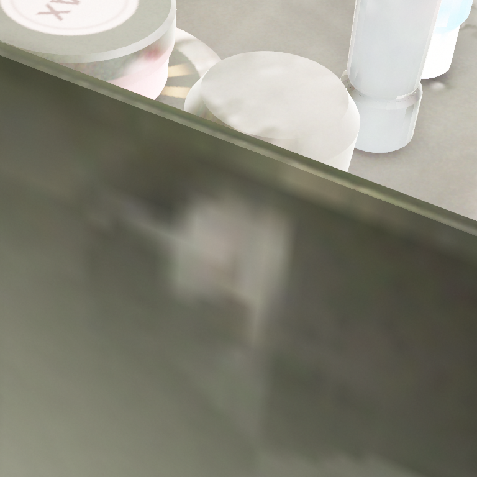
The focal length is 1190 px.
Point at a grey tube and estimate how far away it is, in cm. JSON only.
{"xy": [372, 56], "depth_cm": 35.5}
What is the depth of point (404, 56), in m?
0.352
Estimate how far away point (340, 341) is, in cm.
30.5
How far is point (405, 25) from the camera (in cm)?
34.5
